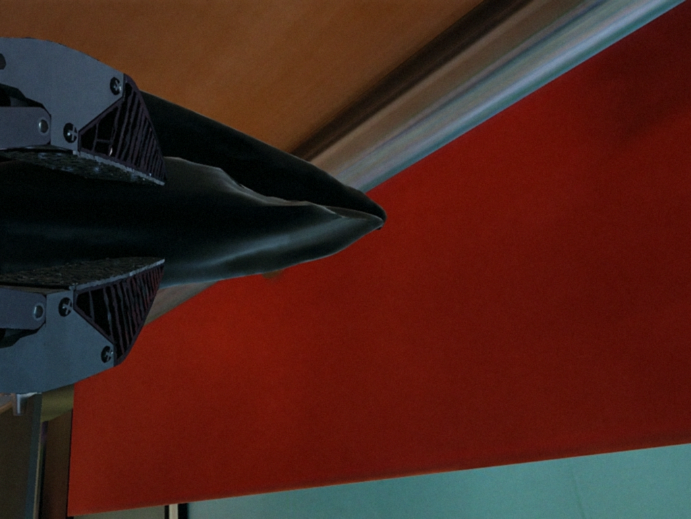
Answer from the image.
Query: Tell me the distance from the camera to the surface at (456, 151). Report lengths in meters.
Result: Around 0.524 metres.
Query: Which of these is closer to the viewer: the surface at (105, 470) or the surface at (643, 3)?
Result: The surface at (643, 3).
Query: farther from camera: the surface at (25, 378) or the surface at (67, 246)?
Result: The surface at (67, 246).
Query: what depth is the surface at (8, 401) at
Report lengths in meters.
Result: Around 1.563 metres.
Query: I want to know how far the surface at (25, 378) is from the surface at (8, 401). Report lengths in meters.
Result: Around 1.771 metres.
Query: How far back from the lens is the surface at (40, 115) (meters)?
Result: Around 0.114 metres.
